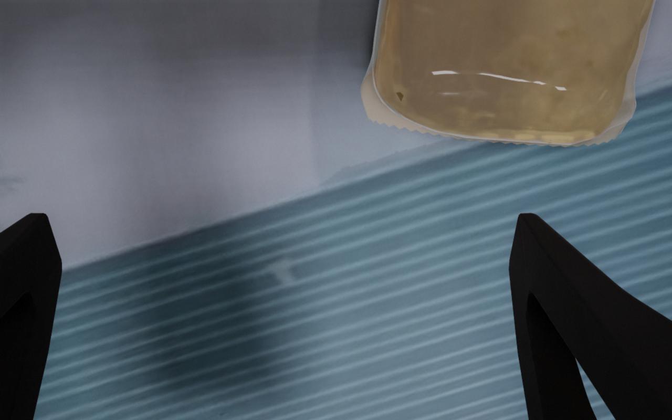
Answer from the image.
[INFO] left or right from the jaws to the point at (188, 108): left
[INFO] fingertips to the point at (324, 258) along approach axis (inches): 1.8
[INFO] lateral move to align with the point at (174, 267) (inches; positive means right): -1.3
